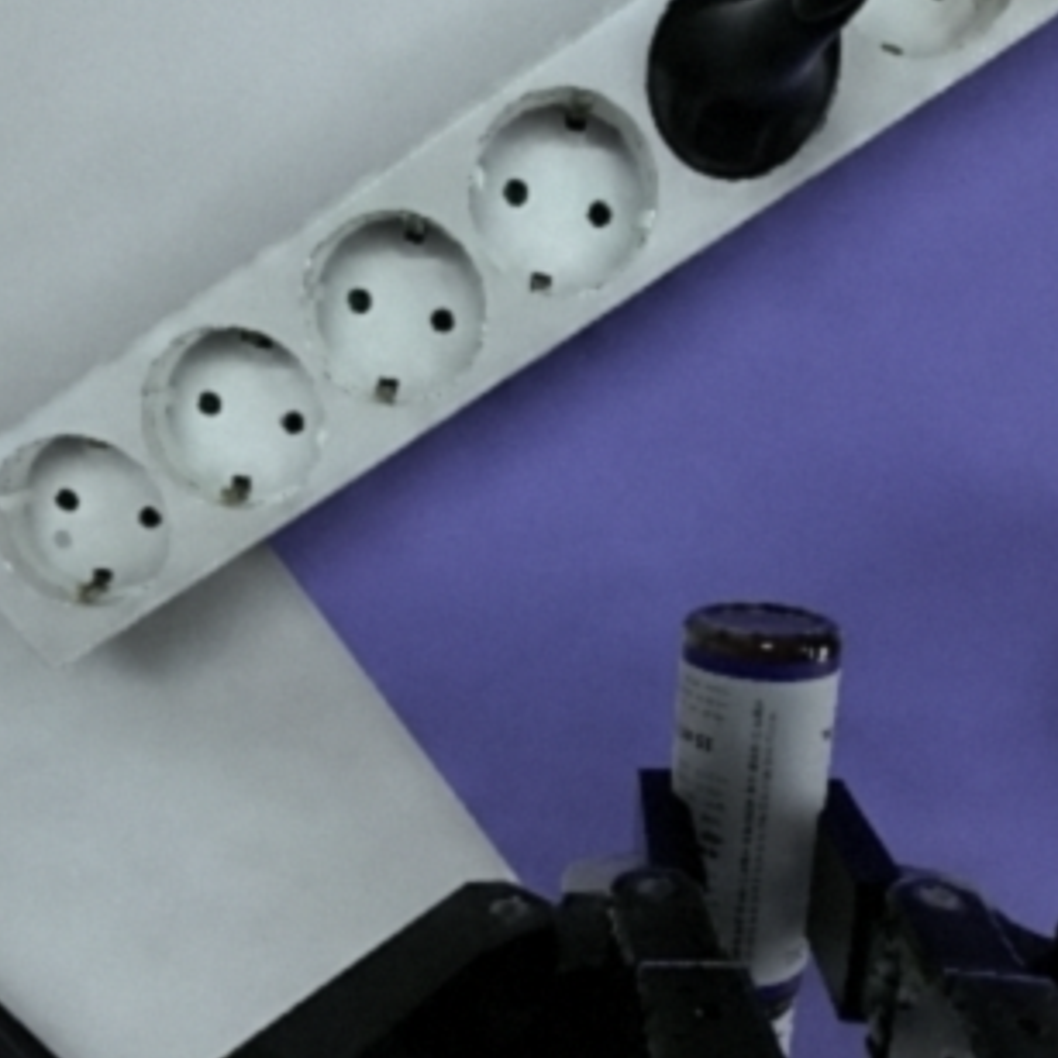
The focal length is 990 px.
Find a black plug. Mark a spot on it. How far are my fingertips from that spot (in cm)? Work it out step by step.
Where the fingertips would meet: at (735, 828), depth: about 16.8 cm
Black plug: at (708, 101), depth: about 19.0 cm
Forward = object depth - fingertip depth = 19.0 - 16.8 = 2.2 cm
Right of the fingertips: about -0.1 cm
Down from the fingertips: about -13.5 cm
Straight-line distance = sqrt(forward^2 + right^2 + down^2) = sqrt(2.2^2 + (-0.1)^2 + (-13.5)^2) = 13.7 cm
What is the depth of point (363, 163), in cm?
23.4
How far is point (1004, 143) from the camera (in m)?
0.238
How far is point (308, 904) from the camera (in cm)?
29.9
